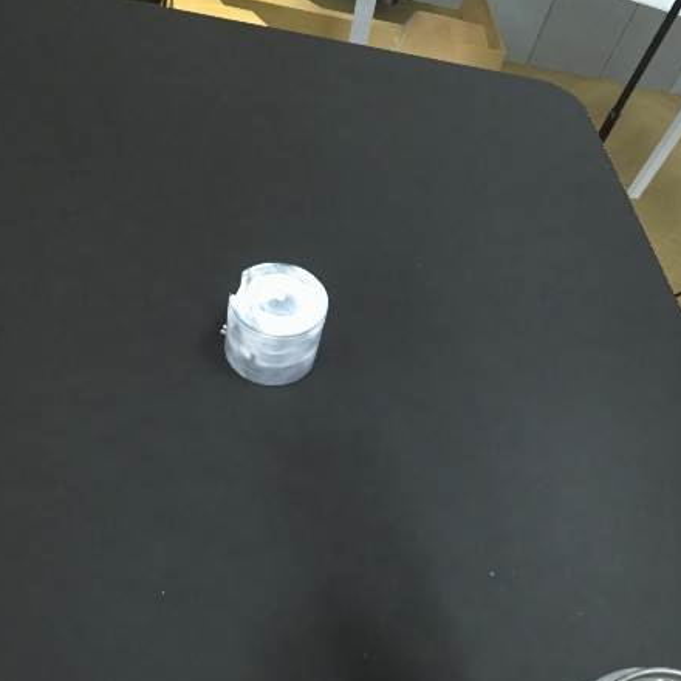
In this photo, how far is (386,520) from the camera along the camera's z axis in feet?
1.165

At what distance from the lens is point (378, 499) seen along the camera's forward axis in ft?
1.190

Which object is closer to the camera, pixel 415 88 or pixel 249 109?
pixel 249 109

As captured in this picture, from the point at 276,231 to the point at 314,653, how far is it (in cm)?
29.6

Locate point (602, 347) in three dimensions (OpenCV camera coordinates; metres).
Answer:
(0.199, 0.005, 0.474)

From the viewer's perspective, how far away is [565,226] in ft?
1.840

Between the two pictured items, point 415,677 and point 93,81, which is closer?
point 415,677

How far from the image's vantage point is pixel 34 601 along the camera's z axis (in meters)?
0.299

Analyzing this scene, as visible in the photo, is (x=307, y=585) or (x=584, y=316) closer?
(x=307, y=585)

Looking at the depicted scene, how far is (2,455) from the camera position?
1.111ft

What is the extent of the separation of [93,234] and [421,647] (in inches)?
13.26

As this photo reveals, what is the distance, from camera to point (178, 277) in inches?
17.23

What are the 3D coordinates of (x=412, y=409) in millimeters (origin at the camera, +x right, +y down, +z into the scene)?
(47, 44, 406)

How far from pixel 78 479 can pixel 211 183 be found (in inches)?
10.23

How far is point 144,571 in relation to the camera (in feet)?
1.035

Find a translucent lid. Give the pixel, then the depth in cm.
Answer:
(271,296), 37.5 cm

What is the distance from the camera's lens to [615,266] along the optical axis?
1.767ft

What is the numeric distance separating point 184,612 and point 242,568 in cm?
3.3
